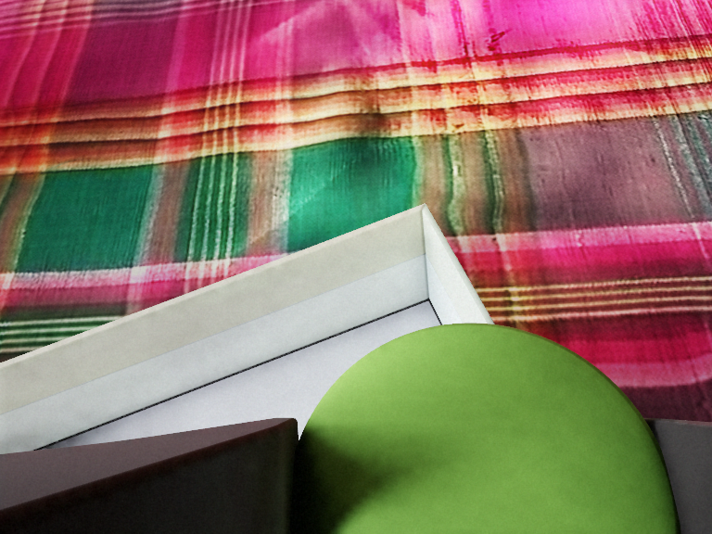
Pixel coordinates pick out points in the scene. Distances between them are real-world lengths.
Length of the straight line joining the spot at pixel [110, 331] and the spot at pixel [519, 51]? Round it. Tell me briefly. Close to 15 cm.
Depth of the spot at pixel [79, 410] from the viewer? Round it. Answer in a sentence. It's 14 cm away.
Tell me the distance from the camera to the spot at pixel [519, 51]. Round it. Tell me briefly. Looks like 21 cm.
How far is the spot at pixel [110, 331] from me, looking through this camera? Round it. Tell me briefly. Somewhere near 13 cm.
